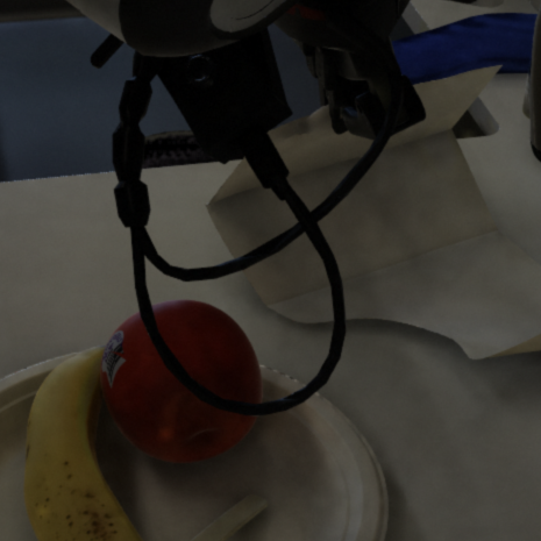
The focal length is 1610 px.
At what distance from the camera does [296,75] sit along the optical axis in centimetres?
148.2

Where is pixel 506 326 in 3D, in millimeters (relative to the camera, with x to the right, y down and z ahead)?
(130, 31, 882)

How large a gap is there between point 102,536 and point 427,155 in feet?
1.203

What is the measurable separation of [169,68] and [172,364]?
0.126 meters

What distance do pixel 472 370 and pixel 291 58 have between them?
2.308ft

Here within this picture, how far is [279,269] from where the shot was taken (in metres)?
0.905

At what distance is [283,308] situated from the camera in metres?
0.892

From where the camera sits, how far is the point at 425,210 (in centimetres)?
95.3

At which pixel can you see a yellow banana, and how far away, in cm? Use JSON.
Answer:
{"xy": [87, 538], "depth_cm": 70.4}

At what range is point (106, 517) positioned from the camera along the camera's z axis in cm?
71.2

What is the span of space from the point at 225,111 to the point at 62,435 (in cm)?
18.0

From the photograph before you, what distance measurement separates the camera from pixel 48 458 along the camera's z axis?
0.739 m

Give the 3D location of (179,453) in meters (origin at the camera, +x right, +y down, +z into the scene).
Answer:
(-0.043, 0.087, 0.762)

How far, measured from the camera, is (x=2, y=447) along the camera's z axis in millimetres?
789

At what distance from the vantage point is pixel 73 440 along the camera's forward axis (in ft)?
2.446
